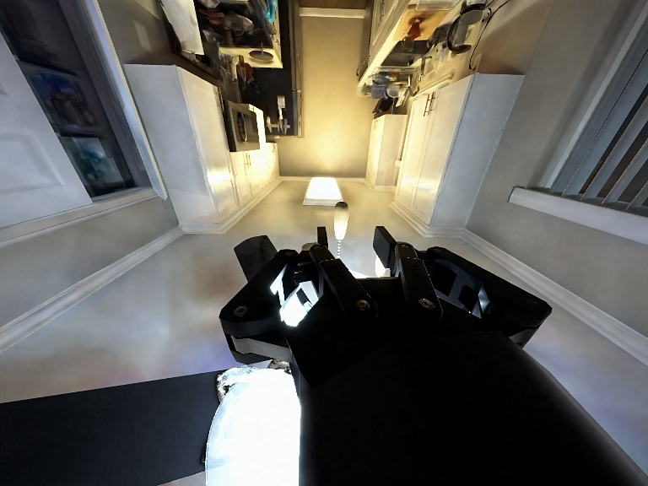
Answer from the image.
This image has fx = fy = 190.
### is the spot at (113, 477) more distant from the lens than the spot at (493, 295)
Write 1 for yes and 0 for no.
1

### Between the spot at (44, 471) and the spot at (479, 271), which is nearer the lens?
the spot at (479, 271)

### Which is closer to the camera if you compare the spot at (337, 232) and the spot at (323, 353)?
the spot at (323, 353)

### How much distance lies between the spot at (113, 477) and the spot at (479, 271), point to point?
0.500 m

### Let me know the depth of the spot at (379, 262).
0.247 m

### dist the spot at (379, 262) to the spot at (323, 353)?
0.197 m

